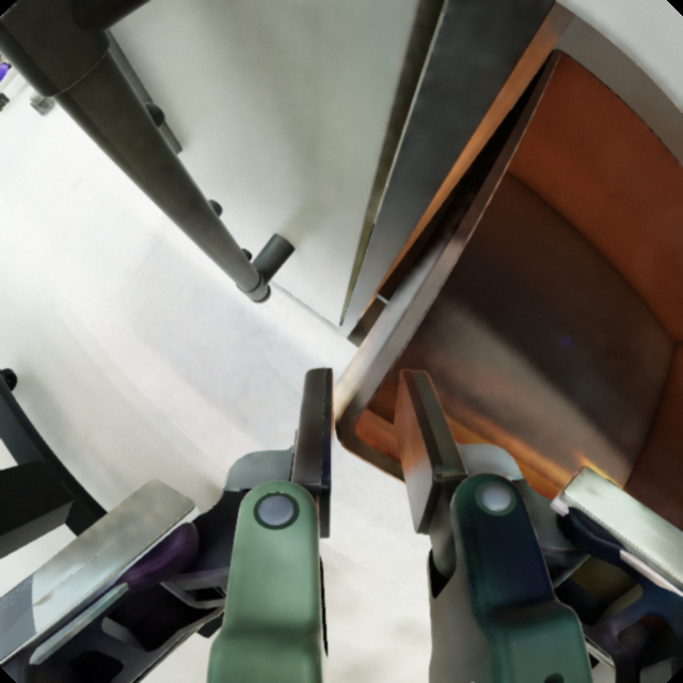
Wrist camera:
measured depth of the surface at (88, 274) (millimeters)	414
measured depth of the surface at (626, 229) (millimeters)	180
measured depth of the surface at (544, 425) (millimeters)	209
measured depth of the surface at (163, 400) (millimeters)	405
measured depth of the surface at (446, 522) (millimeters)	48
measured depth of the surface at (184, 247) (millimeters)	423
